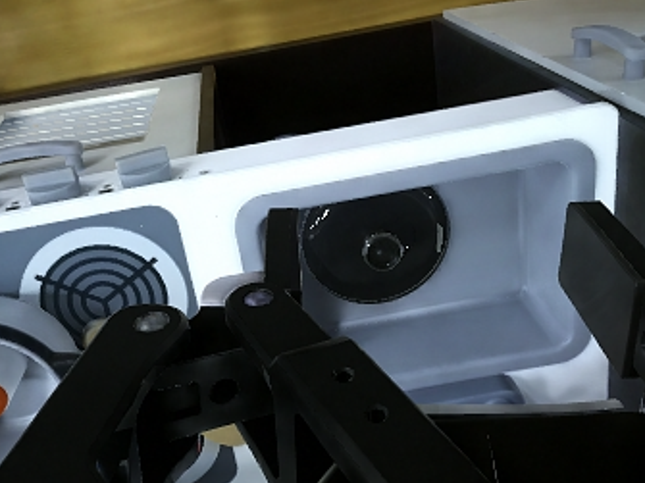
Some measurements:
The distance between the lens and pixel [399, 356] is 0.580 metres.
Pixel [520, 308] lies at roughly 0.616 metres from the camera.
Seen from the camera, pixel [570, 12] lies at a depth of 0.782 metres.
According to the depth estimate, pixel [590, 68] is 0.573 metres from the camera.
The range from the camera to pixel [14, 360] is 0.486 metres.
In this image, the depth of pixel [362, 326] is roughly 0.621 metres.
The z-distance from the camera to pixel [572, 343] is 0.571 metres.
